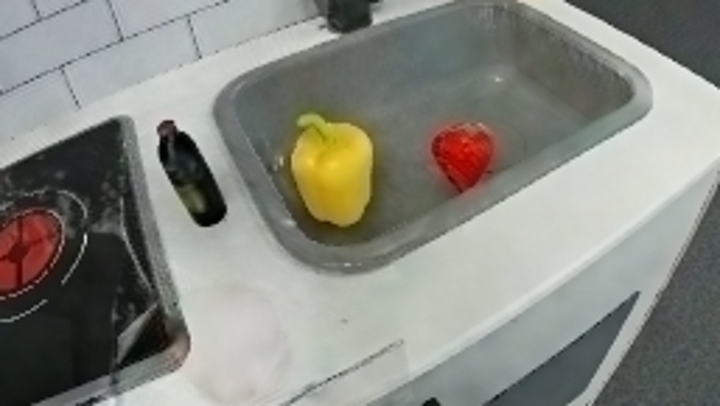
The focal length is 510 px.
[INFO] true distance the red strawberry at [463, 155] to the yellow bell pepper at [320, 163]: 9 centimetres
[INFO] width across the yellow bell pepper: 4 centimetres
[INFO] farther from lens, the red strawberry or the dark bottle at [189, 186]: The red strawberry
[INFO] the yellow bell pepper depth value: 28 centimetres
